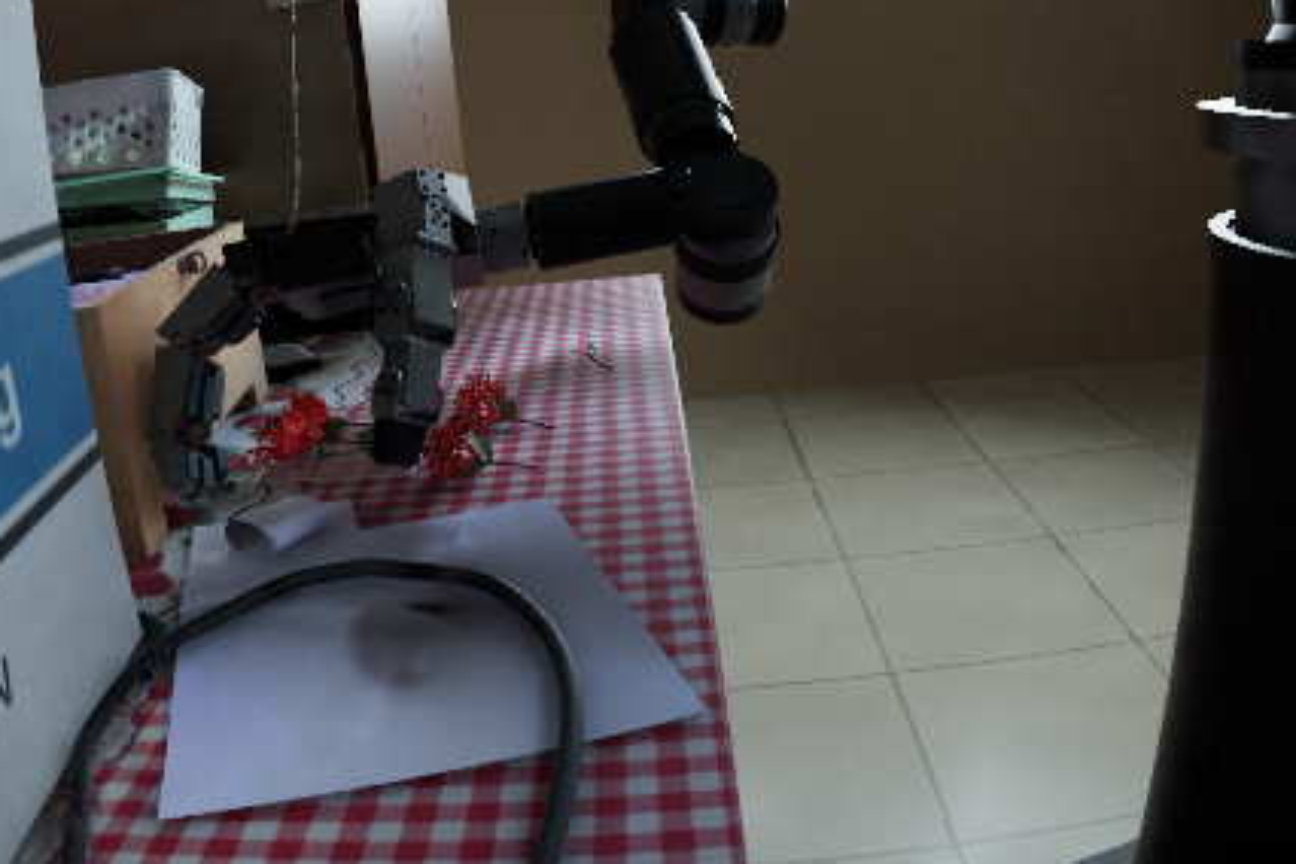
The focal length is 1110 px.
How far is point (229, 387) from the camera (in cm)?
82.8
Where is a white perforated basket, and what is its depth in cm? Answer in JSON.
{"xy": [171, 98], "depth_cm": 92.1}
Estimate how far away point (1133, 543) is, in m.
2.003
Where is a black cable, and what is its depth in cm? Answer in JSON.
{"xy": [549, 847], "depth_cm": 32.8}
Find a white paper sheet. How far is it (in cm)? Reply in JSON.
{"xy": [397, 689], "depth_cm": 44.8}
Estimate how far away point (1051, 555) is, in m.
2.018
